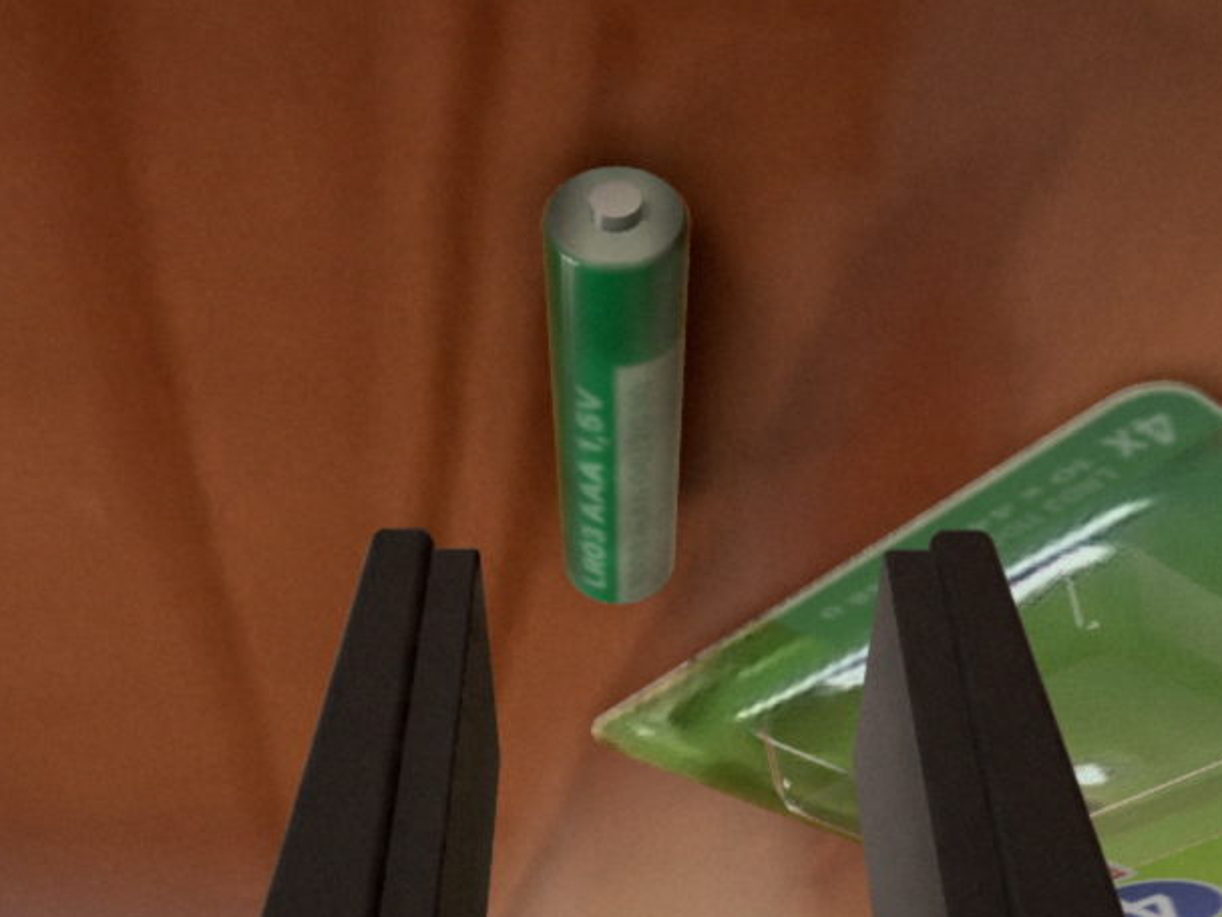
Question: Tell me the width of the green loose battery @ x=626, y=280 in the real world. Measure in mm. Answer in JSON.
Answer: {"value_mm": 10}

